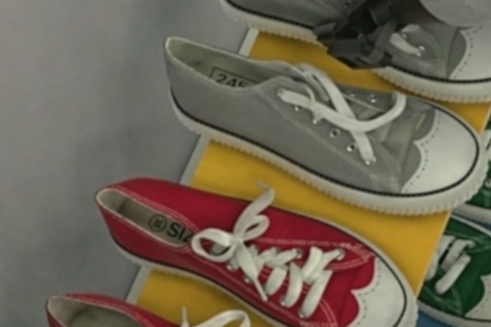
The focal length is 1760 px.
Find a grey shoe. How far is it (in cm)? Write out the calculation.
Location: (324, 150)
Opposite edges: (169, 86), (482, 180)
Size in pixels = sqrt((482 - 169)**2 + (180 - 86)**2) = 327 px
Physical size ~ 24.9 cm
Depth = focal length * physical size / size in pixels = 1760 * 24.9 / 327 = 134.0 cm
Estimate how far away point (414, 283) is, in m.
1.326
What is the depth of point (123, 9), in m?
1.414
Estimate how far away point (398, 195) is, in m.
1.319
